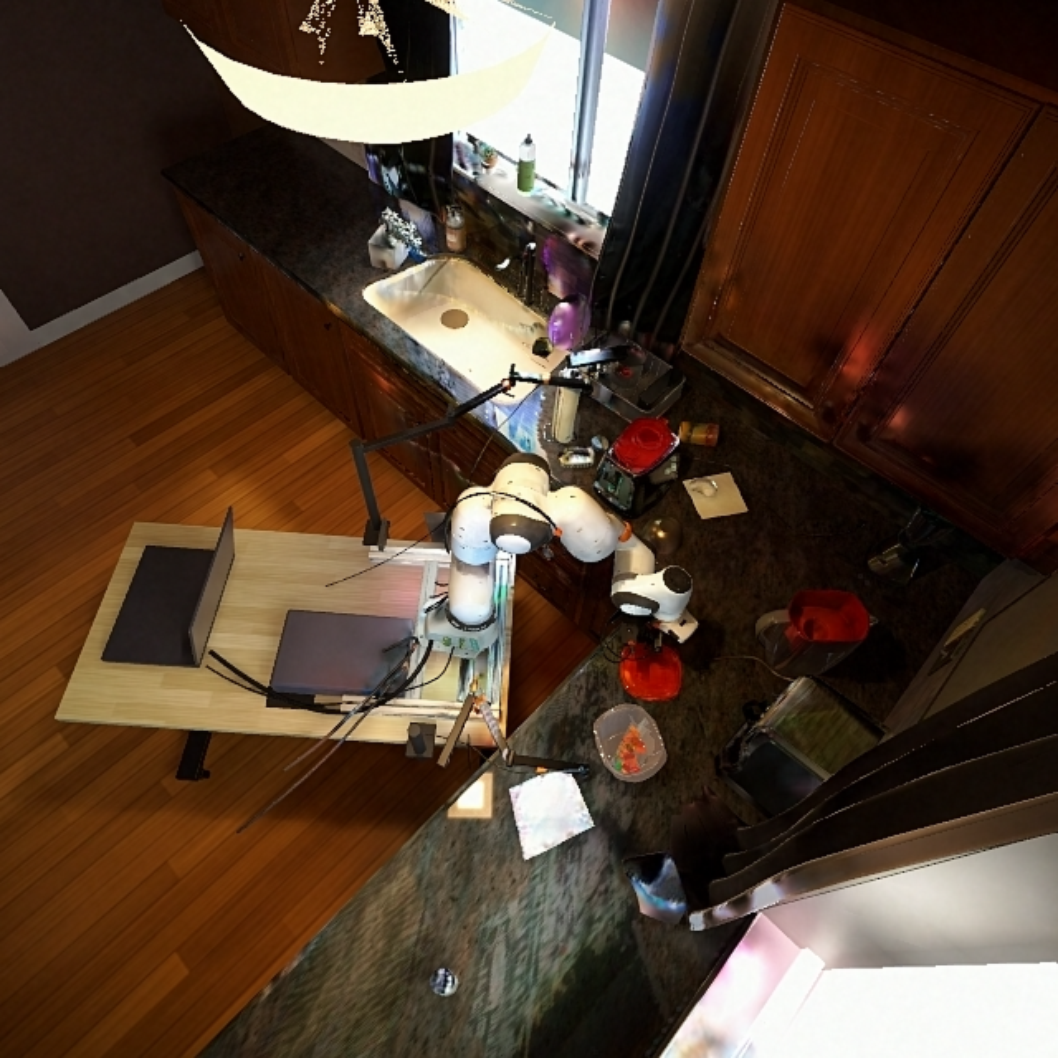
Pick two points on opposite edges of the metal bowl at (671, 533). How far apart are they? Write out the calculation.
True size ≈ 11.8 cm
Edge pixels: (649, 519), (679, 548)
Size in pixels = √((679 − 649)² + (548 − 519)²) = 42 px
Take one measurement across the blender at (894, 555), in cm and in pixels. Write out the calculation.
True size ≈ 13.8 cm
Edge pixels: (871, 544), (915, 565)
Size in pixels = √((915 − 871)² + (565 − 544)²) = 49 px
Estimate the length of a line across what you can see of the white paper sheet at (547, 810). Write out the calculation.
True size ≈ 16.5 cm
Edge pixels: (517, 824), (581, 795)
Size in pixels = √((581 − 517)² + (824 − 795)²) = 70 px
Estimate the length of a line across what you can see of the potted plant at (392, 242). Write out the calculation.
True size ≈ 17.8 cm
Edge pixels: (380, 219), (402, 262)
Size in pixels = √((402 − 380)² + (262 − 219)²) = 48 px
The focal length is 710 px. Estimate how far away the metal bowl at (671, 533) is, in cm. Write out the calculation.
Depth = focal length × true size / size in pixels = 710 × 11.8 / 42 = 199.5 cm
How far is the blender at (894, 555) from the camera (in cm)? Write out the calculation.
Depth = focal length × true size / size in pixels = 710 × 13.8 / 49 = 200.0 cm
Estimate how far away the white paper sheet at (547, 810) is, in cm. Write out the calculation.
Depth = focal length × true size / size in pixels = 710 × 16.5 / 70 = 167.4 cm
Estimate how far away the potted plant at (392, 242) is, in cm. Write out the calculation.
Depth = focal length × true size / size in pixels = 710 × 17.8 / 48 = 263.3 cm
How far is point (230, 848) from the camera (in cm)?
241.8
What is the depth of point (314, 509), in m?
3.17
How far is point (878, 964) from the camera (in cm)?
123.0
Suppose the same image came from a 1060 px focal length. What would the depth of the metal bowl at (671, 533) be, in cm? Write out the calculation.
Depth = focal length × true size / size in pixels = 1060 × 11.8 / 42 = 297.8 cm
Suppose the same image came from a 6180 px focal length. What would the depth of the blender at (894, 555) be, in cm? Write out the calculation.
Depth = focal length × true size / size in pixels = 6180 × 13.8 / 49 = 1740.5 cm
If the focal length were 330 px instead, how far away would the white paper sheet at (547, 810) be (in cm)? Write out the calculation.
Depth = focal length × true size / size in pixels = 330 × 16.5 / 70 = 77.8 cm
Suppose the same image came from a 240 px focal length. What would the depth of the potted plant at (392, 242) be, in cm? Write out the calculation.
Depth = focal length × true size / size in pixels = 240 × 17.8 / 48 = 89.0 cm
